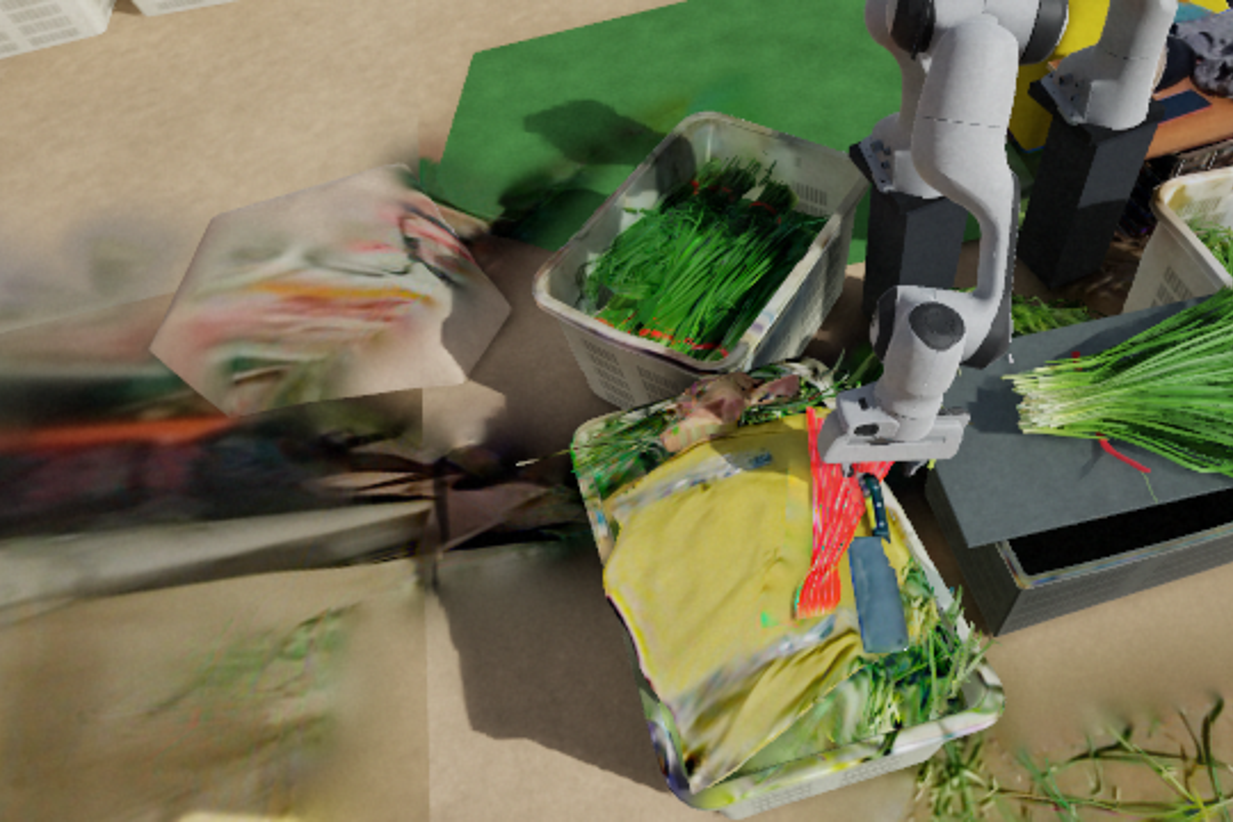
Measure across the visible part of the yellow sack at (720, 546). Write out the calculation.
Actual span ~ 44.6 cm
Edge pixels: (687, 446), (782, 732)
Apparent span = sqrt((782 - 687)**2 + (732 - 446)**2) = 301 px
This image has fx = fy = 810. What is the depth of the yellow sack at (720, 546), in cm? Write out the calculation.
Distance from the camera = focal length * actual span / apparent span = 810 * 44.6 / 301 = 120.0 cm
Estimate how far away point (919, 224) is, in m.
1.583
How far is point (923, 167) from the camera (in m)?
1.002
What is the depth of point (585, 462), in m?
1.354
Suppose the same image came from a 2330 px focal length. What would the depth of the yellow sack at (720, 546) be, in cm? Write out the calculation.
Distance from the camera = focal length * actual span / apparent span = 2330 * 44.6 / 301 = 345.2 cm
